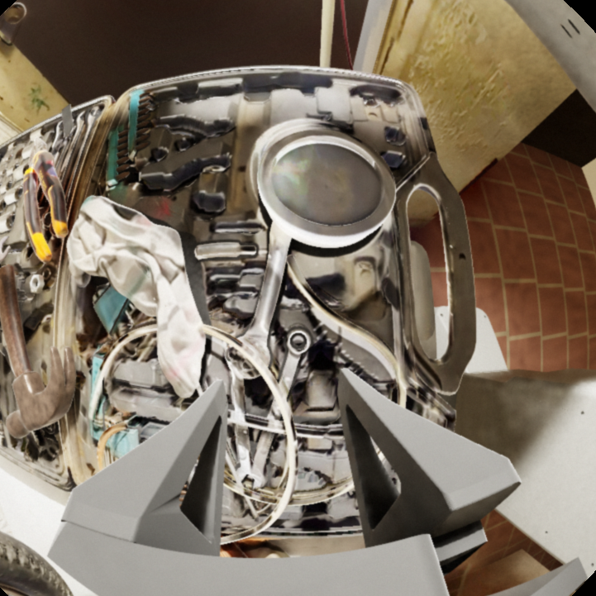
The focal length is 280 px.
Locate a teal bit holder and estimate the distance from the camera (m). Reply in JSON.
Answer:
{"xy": [131, 121], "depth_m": 0.226}

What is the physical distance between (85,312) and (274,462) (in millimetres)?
215

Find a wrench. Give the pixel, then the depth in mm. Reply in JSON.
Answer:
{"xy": [287, 384], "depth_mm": 196}

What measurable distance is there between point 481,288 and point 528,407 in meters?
1.168

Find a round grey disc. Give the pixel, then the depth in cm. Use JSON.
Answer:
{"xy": [339, 169], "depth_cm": 19.9}

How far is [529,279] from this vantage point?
1.200 metres

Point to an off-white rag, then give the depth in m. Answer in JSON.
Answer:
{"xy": [98, 229], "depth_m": 0.162}

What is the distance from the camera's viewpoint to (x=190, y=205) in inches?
8.72

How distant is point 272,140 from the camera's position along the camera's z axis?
0.748ft

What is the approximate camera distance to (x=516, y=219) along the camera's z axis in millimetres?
1245

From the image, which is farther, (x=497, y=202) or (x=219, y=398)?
(x=497, y=202)

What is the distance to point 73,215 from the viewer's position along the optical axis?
20.4cm

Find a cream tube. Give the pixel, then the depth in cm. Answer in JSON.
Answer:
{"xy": [263, 368], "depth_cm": 18.3}

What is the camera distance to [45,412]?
0.156m

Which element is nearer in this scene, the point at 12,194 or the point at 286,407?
the point at 286,407

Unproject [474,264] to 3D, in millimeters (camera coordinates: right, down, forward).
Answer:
(880, -166, 1199)

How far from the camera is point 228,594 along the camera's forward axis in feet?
0.080

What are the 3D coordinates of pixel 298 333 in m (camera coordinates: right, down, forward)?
(0.000, 0.026, 0.206)

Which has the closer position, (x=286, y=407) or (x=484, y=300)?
(x=286, y=407)

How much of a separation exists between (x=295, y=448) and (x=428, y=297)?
17.4cm

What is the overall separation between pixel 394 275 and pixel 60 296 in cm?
29.2

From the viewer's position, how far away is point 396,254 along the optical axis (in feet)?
0.683
